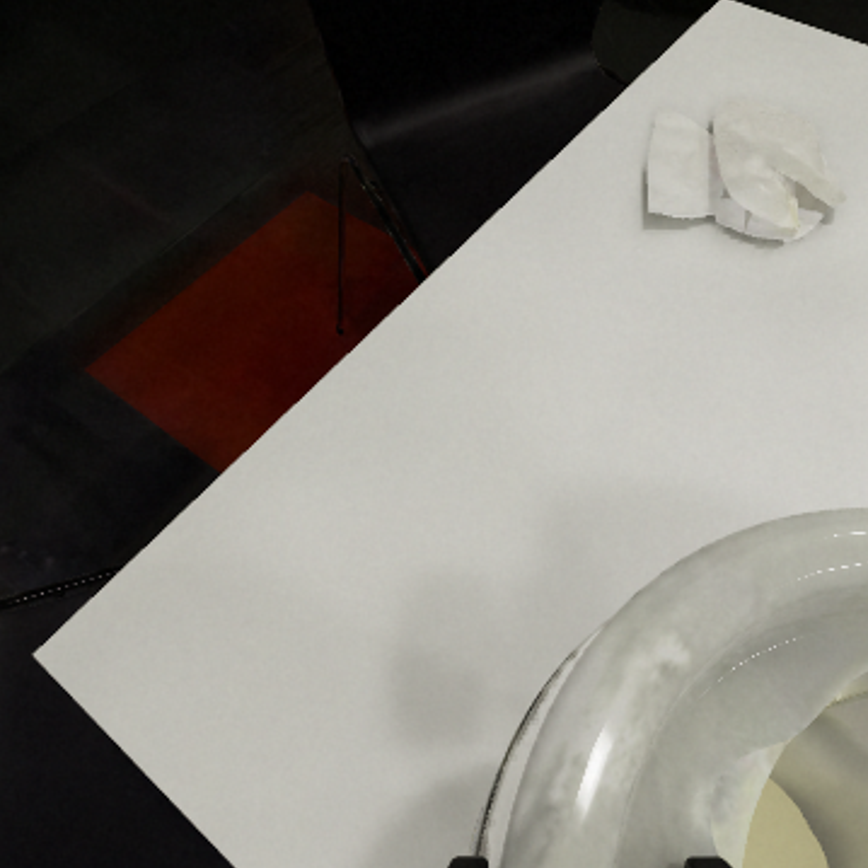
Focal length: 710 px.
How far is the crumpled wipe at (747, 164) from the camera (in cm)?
51.1
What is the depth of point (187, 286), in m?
1.451
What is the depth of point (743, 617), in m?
0.084
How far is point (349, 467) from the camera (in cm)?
40.6
